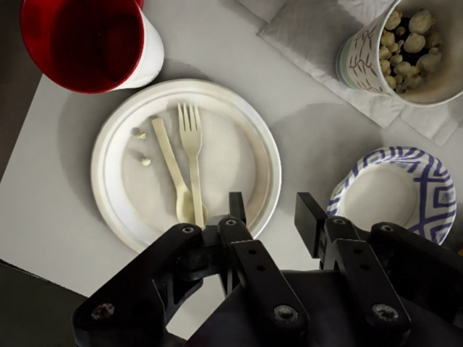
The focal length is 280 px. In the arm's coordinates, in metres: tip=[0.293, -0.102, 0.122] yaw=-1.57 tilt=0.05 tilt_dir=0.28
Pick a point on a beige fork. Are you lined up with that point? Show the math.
Beige fork: pixel (192, 139)
Spot straight below the gripper: (246, 152)
Error right in the picture ≈ -0.063 m
Error up in the picture ≈ 0.016 m
Picture right, in the arm's axes = (cos(yaw), sin(yaw)) = (cos(-1.57), sin(-1.57)) = (0.001, -1.000)
Picture up, in the arm's axes = (-sin(yaw), cos(yaw)) = (1.000, 0.001)
Move = error right * picture right + error up * picture up = -0.063 * (0.001, -1.000) + 0.016 * (1.000, 0.001) = (0.016, 0.063) m
Target = tip + move = (0.293, -0.102) + (0.016, 0.063) = (0.309, -0.039) m
Length of the move = sqrt(0.016^2 + 0.063^2) = 0.065 m
Lined up (within 0.02 m)? 0.065 >= 0.02, so no
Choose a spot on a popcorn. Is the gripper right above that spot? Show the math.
Popcorn: pixel (423, 22)
Spot straight below the gripper: (246, 152)
Error right in the picture ≈ 0.137 m
Error up in the picture ≈ 0.126 m
Picture right, in the arm's axes = (cos(yaw), sin(yaw)) = (cos(-1.57), sin(-1.57)) = (0.001, -1.000)
Picture up, in the arm's axes = (-sin(yaw), cos(yaw)) = (1.000, 0.001)
Move = error right * picture right + error up * picture up = 0.137 * (0.001, -1.000) + 0.126 * (1.000, 0.001) = (0.126, -0.137) m
Target = tip + move = (0.293, -0.102) + (0.126, -0.137) = (0.419, -0.239) m
Length of the move = sqrt(0.126^2 + (-0.137)^2) = 0.186 m
Lined up (within 0.02 m)? 0.186 >= 0.02, so no
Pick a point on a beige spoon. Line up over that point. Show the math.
Beige spoon: pixel (188, 212)
Spot straight below the gripper: (246, 152)
Error right in the picture ≈ -0.070 m
Error up in the picture ≈ -0.076 m
Picture right, in the arm's axes = (cos(yaw), sin(yaw)) = (cos(-1.57), sin(-1.57)) = (0.001, -1.000)
Picture up, in the arm's axes = (-sin(yaw), cos(yaw)) = (1.000, 0.001)
Move = error right * picture right + error up * picture up = -0.070 * (0.001, -1.000) + (-0.076) * (1.000, 0.001) = (-0.076, 0.070) m
Target = tip + move = (0.293, -0.102) + (-0.076, 0.070) = (0.217, -0.032) m
Length of the move = sqrt((-0.076)^2 + 0.070^2) = 0.103 m
Lined up before the move (within 0.02 m)? 0.103 >= 0.02, so no
